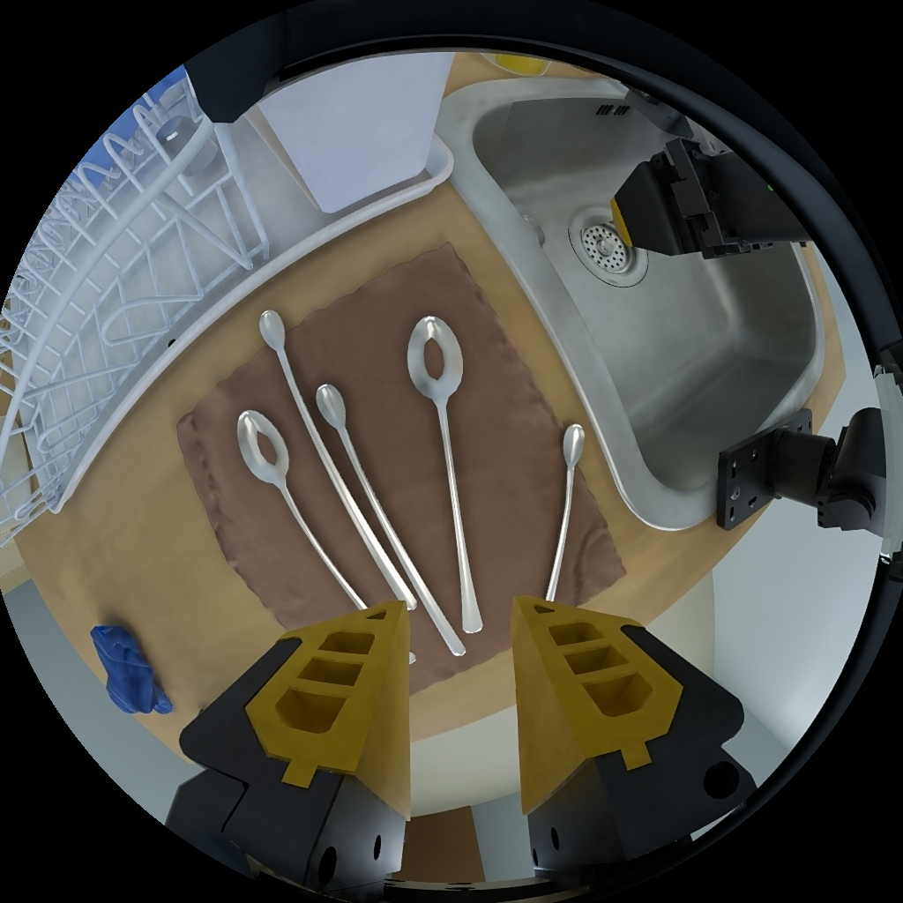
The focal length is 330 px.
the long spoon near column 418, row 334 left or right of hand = left
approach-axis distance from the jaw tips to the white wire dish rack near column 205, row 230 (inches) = 1.2
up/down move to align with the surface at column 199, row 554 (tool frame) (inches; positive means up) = -2.0
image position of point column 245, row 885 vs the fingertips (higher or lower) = lower
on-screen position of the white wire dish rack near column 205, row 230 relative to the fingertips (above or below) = above
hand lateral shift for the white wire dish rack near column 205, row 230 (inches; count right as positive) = -3.5
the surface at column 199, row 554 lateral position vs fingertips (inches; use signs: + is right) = -6.9
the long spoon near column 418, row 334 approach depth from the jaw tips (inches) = 4.1
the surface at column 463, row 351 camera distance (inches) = 6.6
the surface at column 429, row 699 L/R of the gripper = left
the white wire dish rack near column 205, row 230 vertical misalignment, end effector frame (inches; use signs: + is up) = +4.8
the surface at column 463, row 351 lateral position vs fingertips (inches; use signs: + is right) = +0.2
